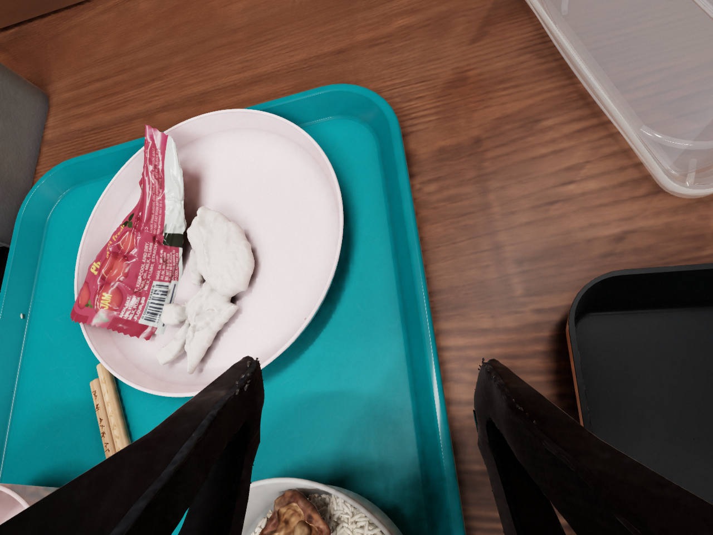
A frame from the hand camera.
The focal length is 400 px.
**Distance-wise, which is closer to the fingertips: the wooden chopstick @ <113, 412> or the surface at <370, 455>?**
surface at <370, 455>

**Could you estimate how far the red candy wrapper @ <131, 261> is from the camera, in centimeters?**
24.1

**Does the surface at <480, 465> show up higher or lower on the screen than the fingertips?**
lower

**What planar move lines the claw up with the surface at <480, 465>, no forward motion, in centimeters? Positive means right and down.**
(5.6, 10.6)

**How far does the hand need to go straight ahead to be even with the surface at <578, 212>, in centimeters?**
13.4

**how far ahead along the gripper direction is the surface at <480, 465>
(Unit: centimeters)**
5.0

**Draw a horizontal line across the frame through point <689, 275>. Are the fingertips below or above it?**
below

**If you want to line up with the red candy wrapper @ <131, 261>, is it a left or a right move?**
left

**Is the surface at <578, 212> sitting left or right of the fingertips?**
right

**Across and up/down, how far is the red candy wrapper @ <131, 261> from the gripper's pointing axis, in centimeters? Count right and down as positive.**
(-14.4, 4.3)

